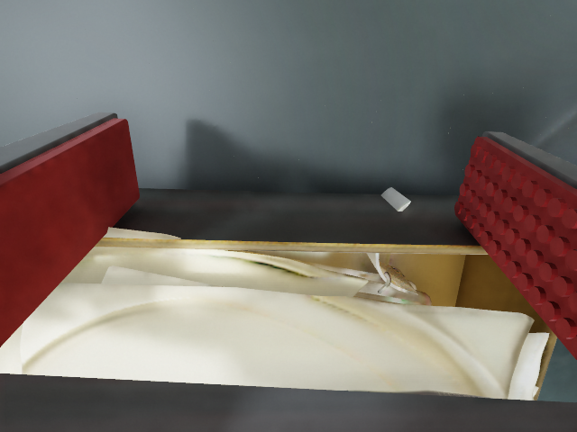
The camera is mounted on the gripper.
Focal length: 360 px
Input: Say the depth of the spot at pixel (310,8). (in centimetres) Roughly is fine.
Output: 11
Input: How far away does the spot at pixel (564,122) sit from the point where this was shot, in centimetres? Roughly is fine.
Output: 13
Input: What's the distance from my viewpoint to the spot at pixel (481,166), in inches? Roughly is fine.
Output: 3
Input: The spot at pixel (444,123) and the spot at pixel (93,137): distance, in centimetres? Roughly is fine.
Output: 11
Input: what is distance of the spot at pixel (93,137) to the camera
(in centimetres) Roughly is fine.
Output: 7
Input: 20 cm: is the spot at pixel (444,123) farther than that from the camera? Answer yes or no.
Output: no
